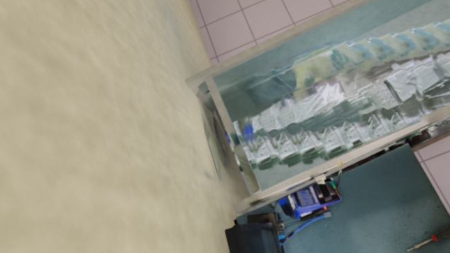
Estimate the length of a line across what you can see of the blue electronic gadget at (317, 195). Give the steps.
True size ≈ 14.9 cm
Opposite edges: (292, 208), (336, 186)
Size in pixels = √((336 - 292)² + (208 - 186)²) = 49 px
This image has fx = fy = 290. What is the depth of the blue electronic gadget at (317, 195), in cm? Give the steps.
Distance from the camera = focal length × true size / size in pixels = 290 × 14.9 / 49 = 88.2 cm
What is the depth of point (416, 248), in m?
0.822
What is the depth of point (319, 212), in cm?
87.4
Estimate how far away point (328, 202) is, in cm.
87.7
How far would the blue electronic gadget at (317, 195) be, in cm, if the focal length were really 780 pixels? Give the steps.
Distance from the camera = focal length × true size / size in pixels = 780 × 14.9 / 49 = 237.2 cm
